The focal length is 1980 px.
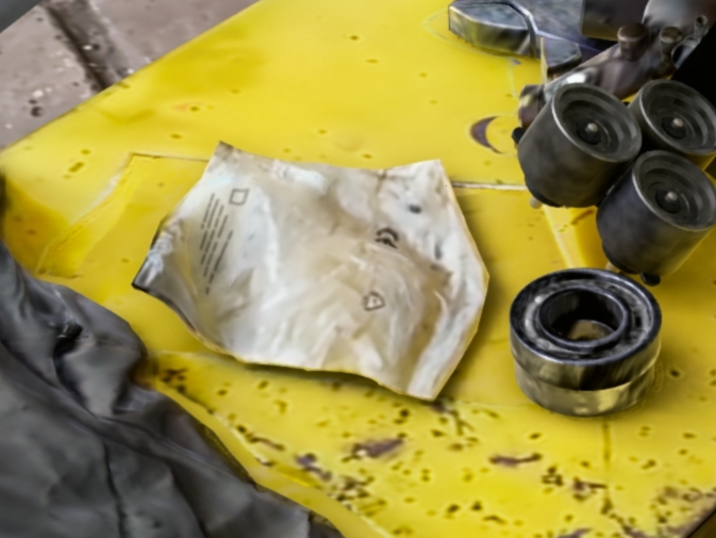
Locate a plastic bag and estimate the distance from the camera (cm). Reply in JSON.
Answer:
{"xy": [394, 312], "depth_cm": 73.2}

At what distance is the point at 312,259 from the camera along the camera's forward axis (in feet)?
2.50

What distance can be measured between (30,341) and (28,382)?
24mm

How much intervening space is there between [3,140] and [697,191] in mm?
1141

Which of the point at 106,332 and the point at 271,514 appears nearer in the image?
the point at 271,514

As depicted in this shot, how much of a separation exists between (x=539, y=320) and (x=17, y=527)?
19.5 cm

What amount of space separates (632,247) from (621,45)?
107 millimetres

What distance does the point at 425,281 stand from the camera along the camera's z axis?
0.76 metres

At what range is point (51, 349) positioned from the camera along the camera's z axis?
0.74 m

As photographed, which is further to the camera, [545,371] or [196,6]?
[196,6]

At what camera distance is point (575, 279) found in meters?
0.72

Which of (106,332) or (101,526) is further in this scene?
(106,332)

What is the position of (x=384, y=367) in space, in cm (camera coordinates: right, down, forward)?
(1.0, 3.5, 71.4)

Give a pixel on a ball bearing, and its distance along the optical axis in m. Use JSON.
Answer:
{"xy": [533, 316], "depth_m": 0.708}

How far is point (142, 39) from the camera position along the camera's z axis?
1903mm

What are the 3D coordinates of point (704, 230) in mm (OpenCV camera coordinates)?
(127, -14, 720)

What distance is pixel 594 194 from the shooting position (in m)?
0.73

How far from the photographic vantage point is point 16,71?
187.3 centimetres

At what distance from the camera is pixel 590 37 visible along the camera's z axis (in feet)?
2.85

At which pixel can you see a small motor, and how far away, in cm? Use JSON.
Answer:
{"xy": [576, 142], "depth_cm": 71.6}
